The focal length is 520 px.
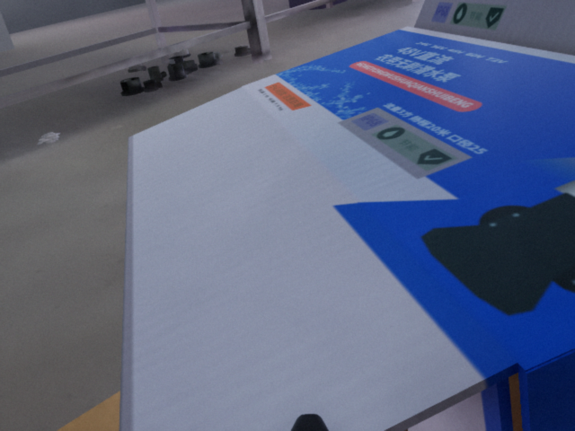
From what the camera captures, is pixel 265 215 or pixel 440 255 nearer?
pixel 440 255

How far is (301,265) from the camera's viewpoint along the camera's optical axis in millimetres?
206

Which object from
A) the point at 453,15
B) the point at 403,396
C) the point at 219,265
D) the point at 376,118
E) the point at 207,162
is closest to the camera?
the point at 403,396

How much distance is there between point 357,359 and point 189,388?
0.057m

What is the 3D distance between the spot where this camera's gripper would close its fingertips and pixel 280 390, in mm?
46

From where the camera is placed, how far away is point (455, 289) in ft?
0.546

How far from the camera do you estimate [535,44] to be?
34.9cm

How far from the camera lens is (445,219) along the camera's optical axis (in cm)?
20.2

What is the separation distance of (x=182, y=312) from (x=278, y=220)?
6.3 cm

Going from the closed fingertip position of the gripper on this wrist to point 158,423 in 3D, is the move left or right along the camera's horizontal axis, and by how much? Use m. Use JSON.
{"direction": "left", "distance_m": 0.045}

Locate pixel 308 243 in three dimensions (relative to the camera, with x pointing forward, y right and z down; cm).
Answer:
(21.8, 0.9, 1.2)

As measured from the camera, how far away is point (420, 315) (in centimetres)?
16.1

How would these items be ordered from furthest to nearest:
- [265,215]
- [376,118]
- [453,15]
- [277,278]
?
[453,15], [376,118], [265,215], [277,278]

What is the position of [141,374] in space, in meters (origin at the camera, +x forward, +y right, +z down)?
(0.185, -0.052, 0.057)

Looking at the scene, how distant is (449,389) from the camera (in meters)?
0.136

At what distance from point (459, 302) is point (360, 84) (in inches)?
9.98

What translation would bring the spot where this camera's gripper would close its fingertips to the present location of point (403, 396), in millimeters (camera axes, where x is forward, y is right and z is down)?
(28, 27, 1)

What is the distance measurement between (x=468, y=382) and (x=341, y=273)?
0.067 meters

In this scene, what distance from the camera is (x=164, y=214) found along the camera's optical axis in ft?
0.972

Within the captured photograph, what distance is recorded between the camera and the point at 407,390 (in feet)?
0.460

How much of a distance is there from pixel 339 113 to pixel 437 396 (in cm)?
23.6

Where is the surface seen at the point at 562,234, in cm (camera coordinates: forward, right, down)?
(17.4, 9.3, 0.7)

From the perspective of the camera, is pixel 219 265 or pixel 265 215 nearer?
pixel 219 265

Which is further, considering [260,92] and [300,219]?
[260,92]

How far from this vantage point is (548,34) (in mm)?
340

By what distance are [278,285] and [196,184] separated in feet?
0.446
